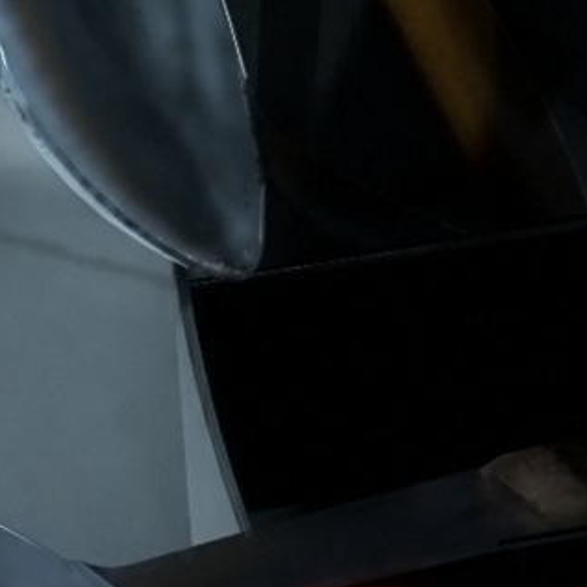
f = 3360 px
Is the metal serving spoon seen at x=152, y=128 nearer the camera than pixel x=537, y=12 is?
yes
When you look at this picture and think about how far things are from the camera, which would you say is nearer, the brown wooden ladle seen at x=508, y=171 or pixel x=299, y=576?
Pixel x=299, y=576 is nearer.
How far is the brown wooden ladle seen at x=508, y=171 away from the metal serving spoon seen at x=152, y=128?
roughly 111 mm
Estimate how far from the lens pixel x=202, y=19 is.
It's roughly 533 mm from the lens.
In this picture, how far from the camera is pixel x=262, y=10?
593 mm from the camera.
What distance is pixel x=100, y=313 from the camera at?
683 mm from the camera.
